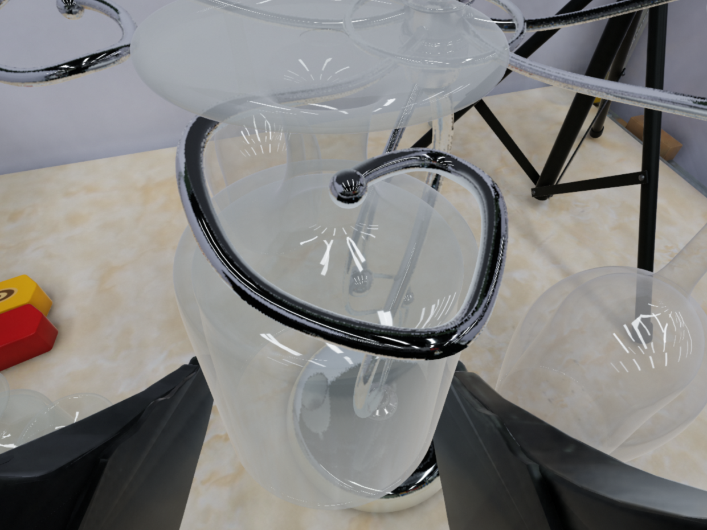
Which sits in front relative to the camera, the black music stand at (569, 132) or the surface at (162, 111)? the black music stand at (569, 132)
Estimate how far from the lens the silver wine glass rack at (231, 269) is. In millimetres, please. 58 mm
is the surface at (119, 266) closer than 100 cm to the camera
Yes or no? yes
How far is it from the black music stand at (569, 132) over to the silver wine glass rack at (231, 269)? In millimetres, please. 502 mm
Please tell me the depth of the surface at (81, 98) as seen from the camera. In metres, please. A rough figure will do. 0.55 m
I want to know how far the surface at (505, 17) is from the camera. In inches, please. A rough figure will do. 26 in
